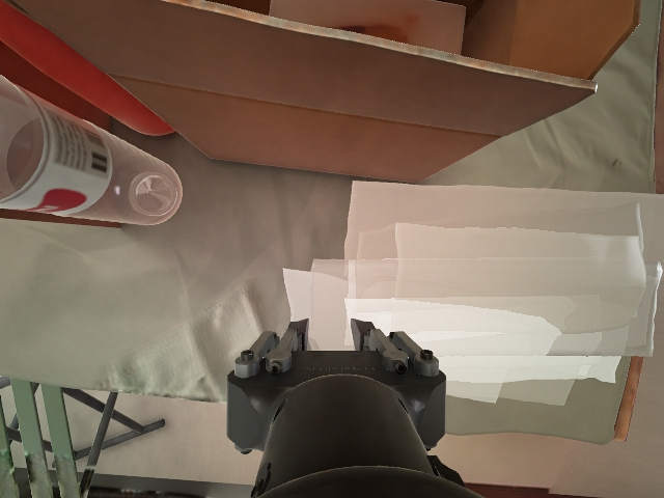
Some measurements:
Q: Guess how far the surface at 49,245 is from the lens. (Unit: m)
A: That's 0.263 m.
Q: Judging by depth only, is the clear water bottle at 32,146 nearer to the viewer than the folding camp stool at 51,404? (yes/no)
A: Yes.
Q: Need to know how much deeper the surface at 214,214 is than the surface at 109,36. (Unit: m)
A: 0.167 m farther.
